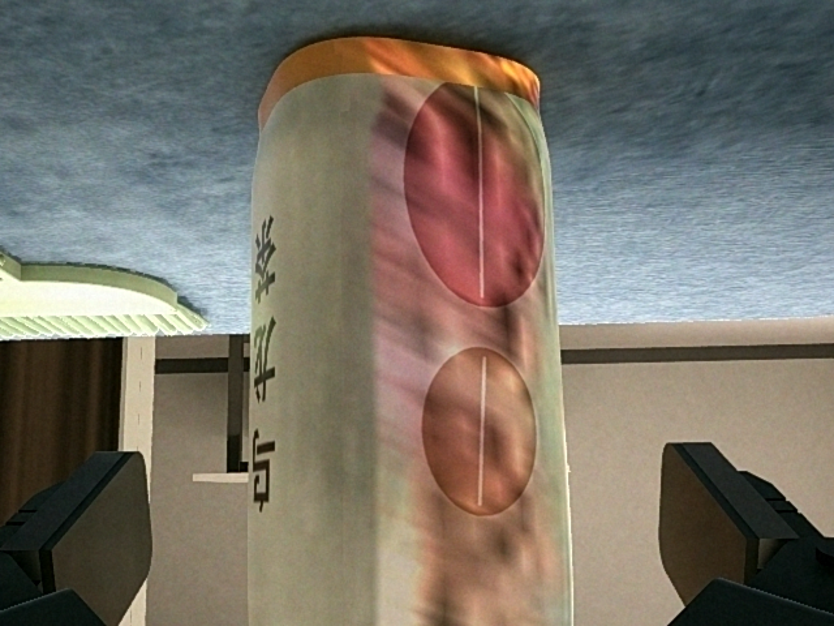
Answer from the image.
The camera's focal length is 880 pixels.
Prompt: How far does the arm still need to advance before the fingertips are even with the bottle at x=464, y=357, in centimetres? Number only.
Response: 2

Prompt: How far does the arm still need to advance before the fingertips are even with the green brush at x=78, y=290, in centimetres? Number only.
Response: 22

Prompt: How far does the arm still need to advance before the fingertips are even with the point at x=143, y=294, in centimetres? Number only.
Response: 22

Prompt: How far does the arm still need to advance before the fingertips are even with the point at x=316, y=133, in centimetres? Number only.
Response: 4

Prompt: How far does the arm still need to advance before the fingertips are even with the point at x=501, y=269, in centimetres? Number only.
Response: 3

